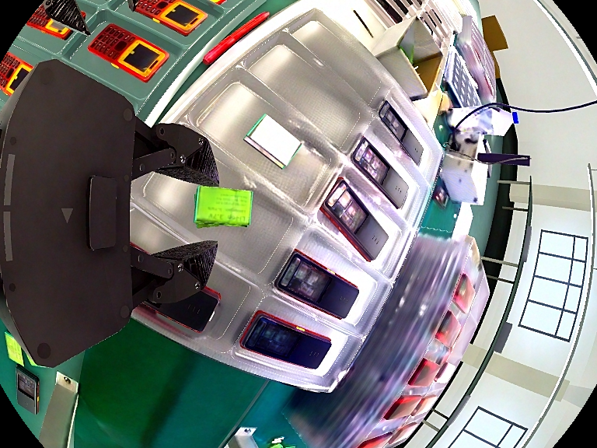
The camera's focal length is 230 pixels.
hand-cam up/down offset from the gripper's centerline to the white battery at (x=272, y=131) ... 9.2 cm up.
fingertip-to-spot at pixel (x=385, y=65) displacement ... 21.4 cm right / 27.2 cm up / 17.1 cm forward.
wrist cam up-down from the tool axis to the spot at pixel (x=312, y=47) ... 24.1 cm up.
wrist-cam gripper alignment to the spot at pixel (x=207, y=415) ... 10.3 cm left / 36.3 cm down.
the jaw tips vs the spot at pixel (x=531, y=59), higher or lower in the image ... Lower.
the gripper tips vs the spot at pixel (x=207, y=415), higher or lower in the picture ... Higher.
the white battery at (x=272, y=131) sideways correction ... 3.9 cm right.
